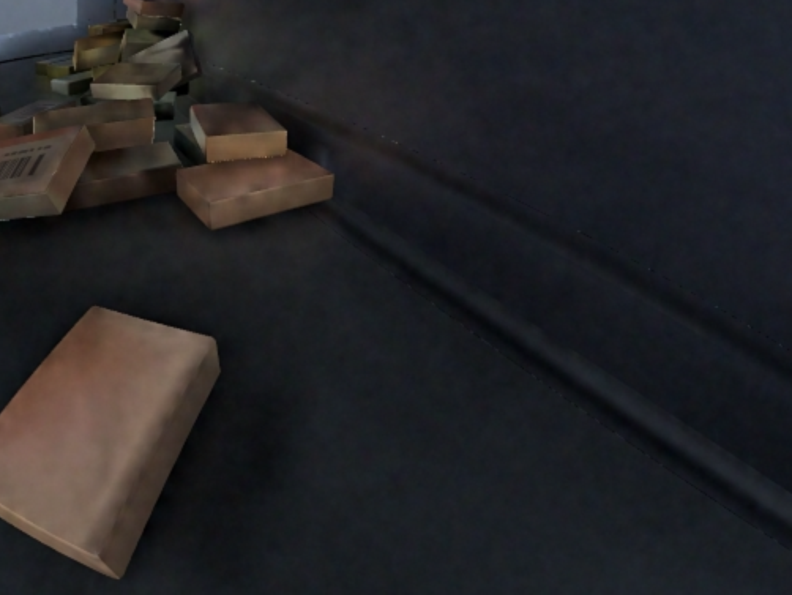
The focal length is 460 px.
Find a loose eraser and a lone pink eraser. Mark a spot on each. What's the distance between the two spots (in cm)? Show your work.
Loose eraser: at (259, 179), depth ~ 12.5 cm
Lone pink eraser: at (147, 379), depth ~ 5.9 cm
Difference in the image plane ~ 3.7 cm
Depth difference = 12.5 - 5.9 = 6.6 cm
Straight-line distance = sqrt(difference in the image plane**2 + depth difference**2) = sqrt(3.7**2 + 6.6**2) = 7.6 cm
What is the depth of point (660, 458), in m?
0.068
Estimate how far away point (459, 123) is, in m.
0.103
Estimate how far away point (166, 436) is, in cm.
5.3
